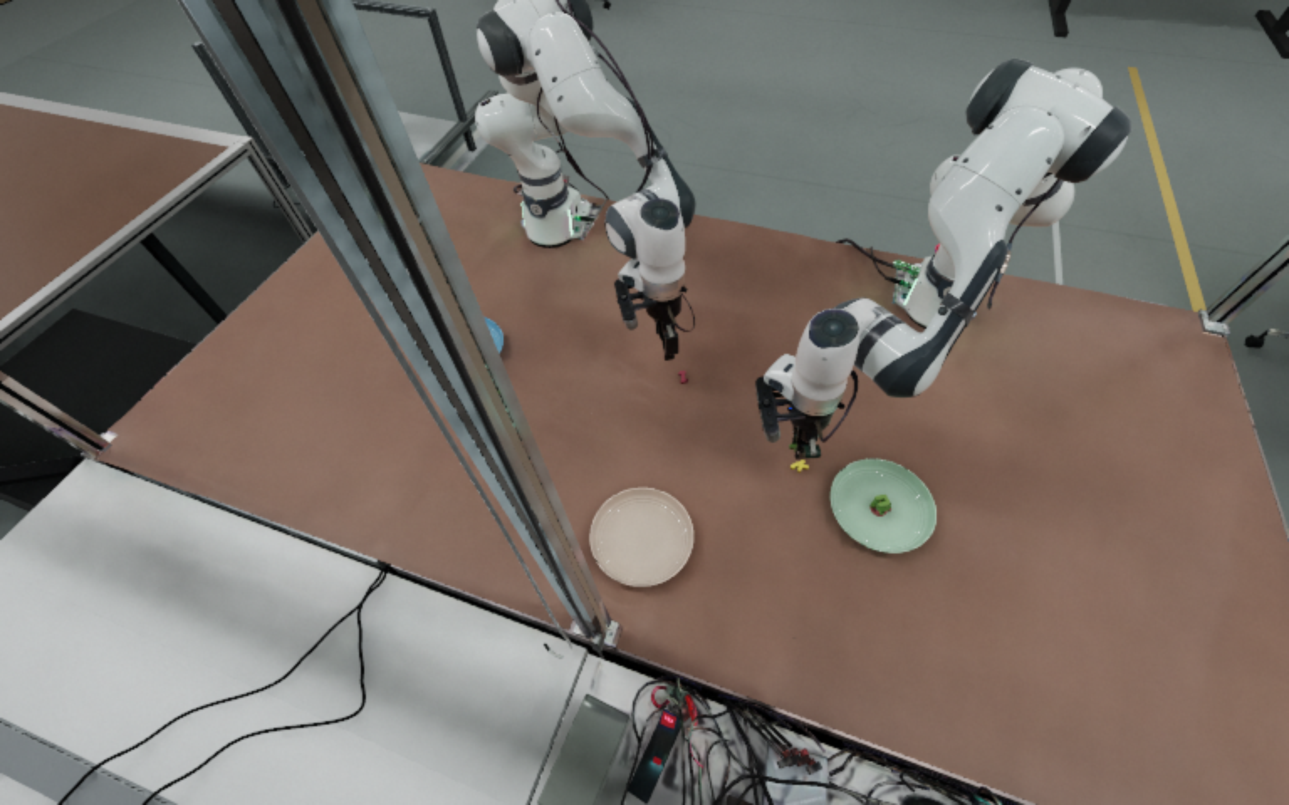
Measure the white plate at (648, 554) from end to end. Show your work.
Physical span ≈ 19.9 cm
Endpoints: (589, 537), (693, 537)
Apparent span = 693 - 589 = 104 px
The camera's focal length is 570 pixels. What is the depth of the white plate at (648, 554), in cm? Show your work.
Depth = focal length × physical span / apparent span = 570 × 19.9 / 104 = 109.1 cm
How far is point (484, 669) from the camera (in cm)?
99.3
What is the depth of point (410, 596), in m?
1.071
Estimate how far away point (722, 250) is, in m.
1.583
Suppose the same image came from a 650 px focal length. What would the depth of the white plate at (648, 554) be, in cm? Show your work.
Depth = focal length × physical span / apparent span = 650 × 19.9 / 104 = 124.4 cm
